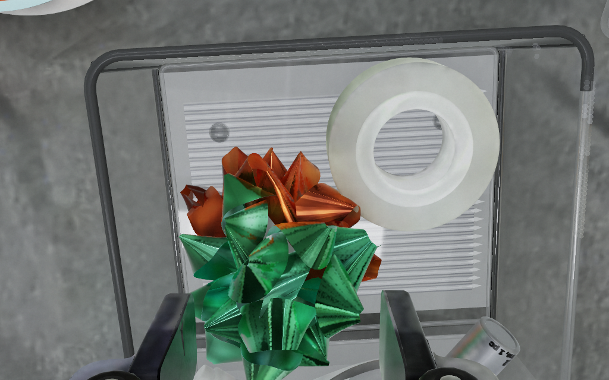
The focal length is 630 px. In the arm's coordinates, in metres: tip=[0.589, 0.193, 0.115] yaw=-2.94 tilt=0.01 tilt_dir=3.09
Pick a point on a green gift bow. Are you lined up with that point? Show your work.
Green gift bow: at (303, 314)
Where the gripper would land: (289, 293)
Gap right in the image ≈ 0.004 m
Gap up in the image ≈ -0.006 m
Image right, in the arm's axes = (cos(yaw), sin(yaw)) = (cos(-2.94), sin(-2.94)) = (-0.980, -0.200)
Image up, in the arm's axes = (-sin(yaw), cos(yaw)) = (0.200, -0.980)
Move = gap right × image right + gap up × image up = 0.004 × (-0.980, -0.200) + (-0.006) × (0.200, -0.980) = (-0.005, 0.005) m
Target = tip + move = (0.589, 0.193) + (-0.005, 0.005) = (0.584, 0.198) m
Length of the move = √((-0.005)² + 0.005²) = 0.007 m
Lined up (within 0.02 m)? 0.007 < 0.02, so yes
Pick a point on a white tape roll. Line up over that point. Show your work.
White tape roll: at (389, 200)
Where the gripper would land: (289, 293)
Gap right in the image ≈ 0.031 m
Gap up in the image ≈ 0.019 m
Image right, in the arm's axes = (cos(yaw), sin(yaw)) = (cos(-2.94), sin(-2.94)) = (-0.980, -0.200)
Image up, in the arm's axes = (-sin(yaw), cos(yaw)) = (0.200, -0.980)
Move = gap right × image right + gap up × image up = 0.031 × (-0.980, -0.200) + 0.019 × (0.200, -0.980) = (-0.027, -0.025) m
Target = tip + move = (0.589, 0.193) + (-0.027, -0.025) = (0.562, 0.168) m
Length of the move = √((-0.027)² + (-0.025)²) = 0.037 m
Lined up already (within 0.02 m)? 0.037 ≥ 0.02, so no
